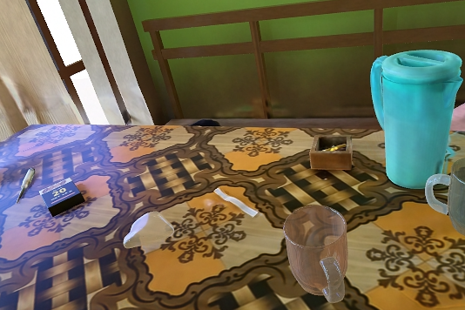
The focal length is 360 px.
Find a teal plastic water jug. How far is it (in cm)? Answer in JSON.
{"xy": [396, 111], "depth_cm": 54.0}
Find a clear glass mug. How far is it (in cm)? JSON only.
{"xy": [313, 272], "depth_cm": 41.2}
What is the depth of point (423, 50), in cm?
56.3
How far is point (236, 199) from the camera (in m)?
0.63
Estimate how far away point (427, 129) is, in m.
0.53
